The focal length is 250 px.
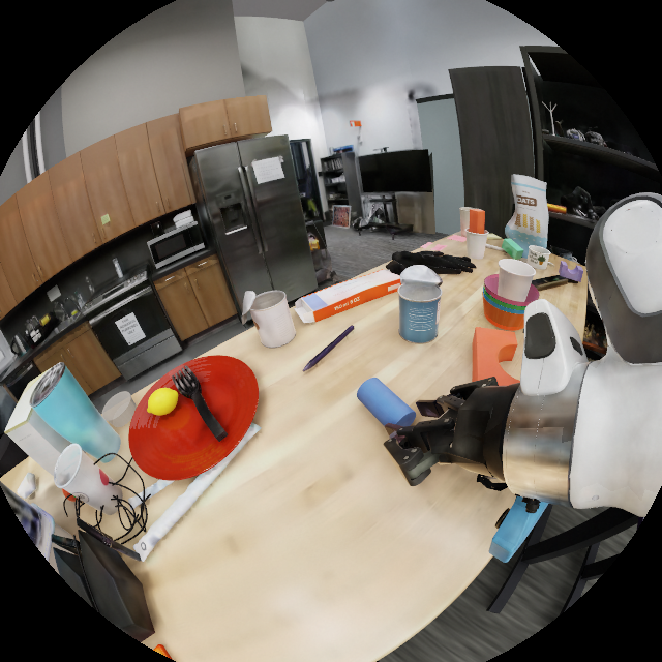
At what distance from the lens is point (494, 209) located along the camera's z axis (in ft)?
3.257

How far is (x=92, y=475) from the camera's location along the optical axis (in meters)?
0.191

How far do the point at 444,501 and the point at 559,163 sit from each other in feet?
5.834

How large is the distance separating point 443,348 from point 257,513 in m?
0.378

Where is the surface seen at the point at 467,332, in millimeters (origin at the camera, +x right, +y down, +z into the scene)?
(256, 3, 427)

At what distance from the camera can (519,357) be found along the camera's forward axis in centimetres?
34.8

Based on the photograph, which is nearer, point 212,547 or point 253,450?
point 212,547

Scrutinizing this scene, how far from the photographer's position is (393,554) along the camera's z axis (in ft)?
0.571

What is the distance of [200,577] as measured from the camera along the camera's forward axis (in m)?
0.155

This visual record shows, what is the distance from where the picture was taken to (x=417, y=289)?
1.450 feet

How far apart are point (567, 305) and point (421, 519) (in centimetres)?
60.4

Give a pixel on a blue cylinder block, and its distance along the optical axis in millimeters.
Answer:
(372,387), 317 millimeters

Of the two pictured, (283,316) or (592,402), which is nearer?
(592,402)

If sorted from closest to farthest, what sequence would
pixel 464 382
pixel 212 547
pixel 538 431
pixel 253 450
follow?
pixel 538 431 < pixel 212 547 < pixel 253 450 < pixel 464 382

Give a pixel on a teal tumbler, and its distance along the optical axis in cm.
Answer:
(77,427), 22.7 cm

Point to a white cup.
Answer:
(509, 287)

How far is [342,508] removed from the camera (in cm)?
22.7

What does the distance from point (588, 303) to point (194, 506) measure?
5.253 feet

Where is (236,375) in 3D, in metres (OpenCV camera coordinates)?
(-0.164, 0.078, 0.411)

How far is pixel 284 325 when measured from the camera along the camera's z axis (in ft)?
1.539

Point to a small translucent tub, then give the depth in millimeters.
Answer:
(119, 404), 360 millimeters
